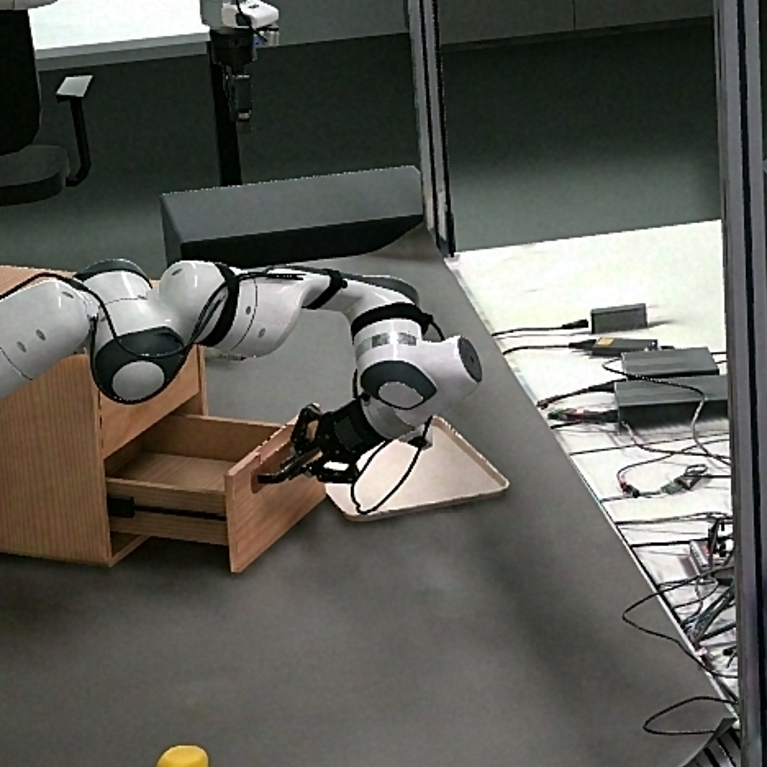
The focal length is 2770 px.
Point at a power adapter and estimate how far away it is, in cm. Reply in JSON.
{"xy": [628, 318], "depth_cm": 502.7}
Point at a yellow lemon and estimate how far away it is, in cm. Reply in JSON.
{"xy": [194, 762], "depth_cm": 338.0}
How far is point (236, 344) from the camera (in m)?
3.679
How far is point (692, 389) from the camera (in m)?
4.515
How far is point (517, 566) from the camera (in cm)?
397.3
